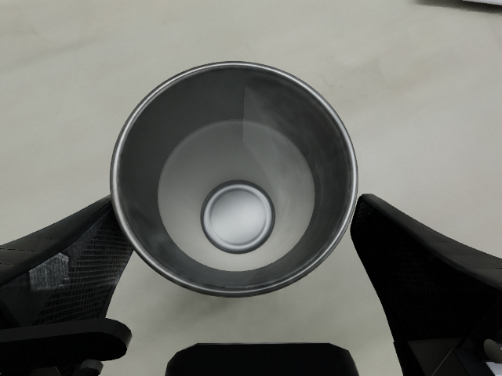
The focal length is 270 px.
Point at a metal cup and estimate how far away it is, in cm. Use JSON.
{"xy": [264, 148], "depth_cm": 13.6}
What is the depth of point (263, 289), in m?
0.084
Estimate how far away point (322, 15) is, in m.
0.270
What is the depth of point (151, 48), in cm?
25.1
